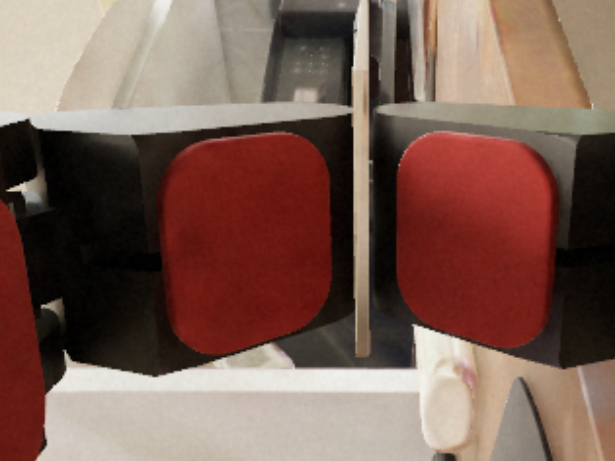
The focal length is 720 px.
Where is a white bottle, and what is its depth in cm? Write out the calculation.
Location: (451, 432)
Endpoints: (419, 391), (478, 386)
Size in pixels = √((478 − 419)² + (391 − 386)²) = 59 px
Physical size ≈ 2.7 cm
Depth = focal length × physical size / size in pixels = 720 × 2.7 / 59 = 32.9 cm
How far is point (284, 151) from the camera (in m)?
0.115
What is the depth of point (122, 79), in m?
0.623
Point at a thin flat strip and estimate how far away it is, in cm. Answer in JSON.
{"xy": [364, 270], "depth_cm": 12.4}
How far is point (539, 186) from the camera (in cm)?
10.8
